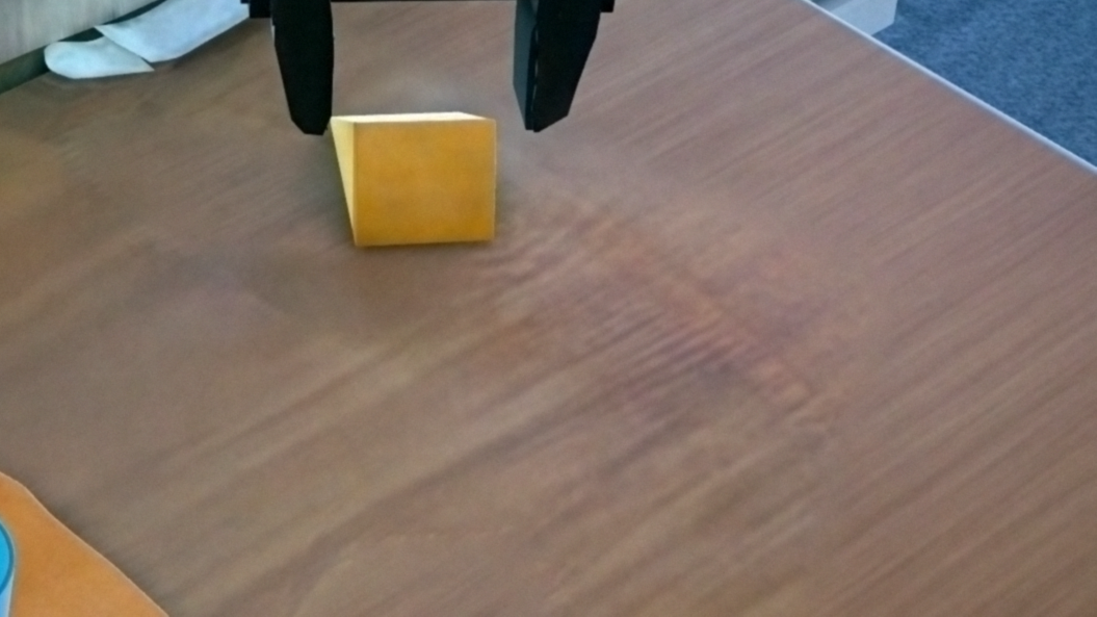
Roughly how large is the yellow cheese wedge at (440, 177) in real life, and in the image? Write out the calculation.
Physical size ~ 4.2 cm
Endpoints: (343, 181), (494, 175)
Apparent size = sqrt((494 - 343)**2 + (181 - 175)**2) = 151 px
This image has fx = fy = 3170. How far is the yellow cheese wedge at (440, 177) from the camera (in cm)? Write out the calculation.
Depth = focal length * physical size / apparent size = 3170 * 4.2 / 151 = 88.2 cm
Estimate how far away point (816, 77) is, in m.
0.908
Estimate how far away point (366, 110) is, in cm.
88.2
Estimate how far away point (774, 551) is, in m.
0.747
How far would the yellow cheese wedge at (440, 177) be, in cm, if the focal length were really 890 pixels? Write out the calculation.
Depth = focal length * physical size / apparent size = 890 * 4.2 / 151 = 24.8 cm
